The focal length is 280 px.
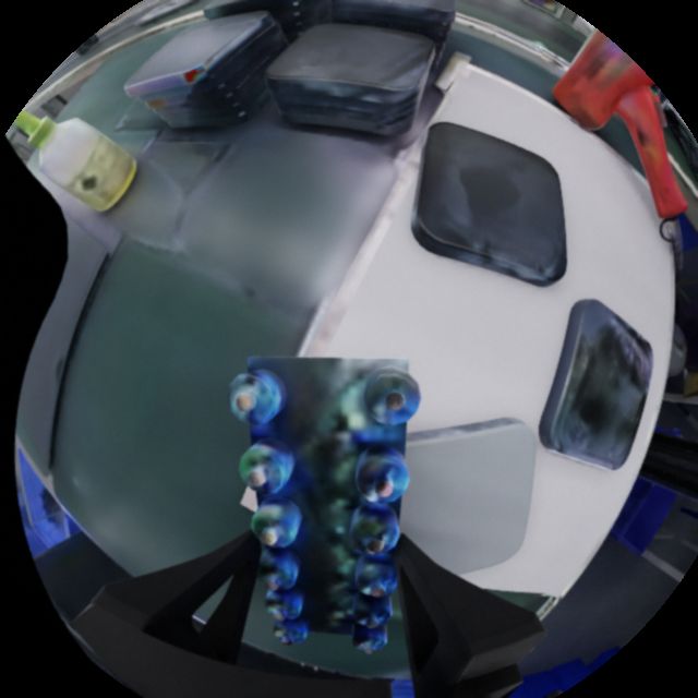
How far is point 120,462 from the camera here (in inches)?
7.00

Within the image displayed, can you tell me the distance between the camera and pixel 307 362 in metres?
0.103

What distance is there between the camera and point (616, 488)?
0.152 meters

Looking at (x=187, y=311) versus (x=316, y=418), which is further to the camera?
(x=187, y=311)

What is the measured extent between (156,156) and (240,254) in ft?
0.574

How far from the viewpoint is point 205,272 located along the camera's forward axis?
0.585 feet

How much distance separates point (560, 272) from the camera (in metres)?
0.148

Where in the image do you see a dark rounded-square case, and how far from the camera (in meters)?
[231, 68], 0.123 meters

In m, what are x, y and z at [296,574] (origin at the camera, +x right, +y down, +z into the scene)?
(-0.024, 0.101, 0.095)

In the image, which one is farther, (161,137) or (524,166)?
(161,137)

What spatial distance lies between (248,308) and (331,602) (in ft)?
0.609

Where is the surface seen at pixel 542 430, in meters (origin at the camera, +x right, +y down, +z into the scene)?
(0.133, 0.056, 0.154)

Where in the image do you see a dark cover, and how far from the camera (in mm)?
(520, 193), 151 mm

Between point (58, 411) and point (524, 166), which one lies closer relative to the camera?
point (524, 166)

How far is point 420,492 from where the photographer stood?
148mm

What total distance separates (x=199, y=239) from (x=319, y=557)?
21.9 centimetres

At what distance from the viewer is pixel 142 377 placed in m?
0.178

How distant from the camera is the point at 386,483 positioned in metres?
0.083

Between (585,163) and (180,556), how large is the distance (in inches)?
21.38
